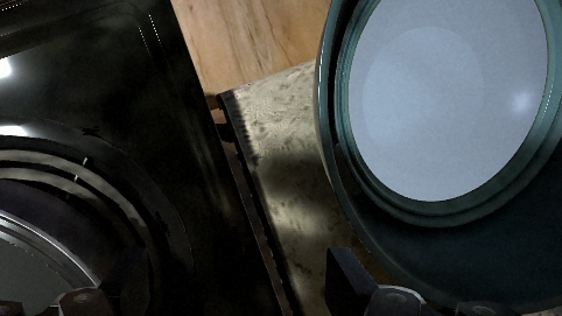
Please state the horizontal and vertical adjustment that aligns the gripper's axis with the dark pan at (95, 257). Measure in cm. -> Left by 7.6 cm / down by 2.2 cm.
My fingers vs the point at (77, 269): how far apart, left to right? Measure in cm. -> Left by 7.4 cm.
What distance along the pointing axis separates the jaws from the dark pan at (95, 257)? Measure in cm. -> 6.5 cm.
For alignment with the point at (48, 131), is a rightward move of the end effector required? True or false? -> False.
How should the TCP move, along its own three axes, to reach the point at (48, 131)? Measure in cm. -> Left by 12.1 cm / up by 4.1 cm / forward by 12.8 cm.
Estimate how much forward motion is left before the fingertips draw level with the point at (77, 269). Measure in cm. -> 3.5 cm.
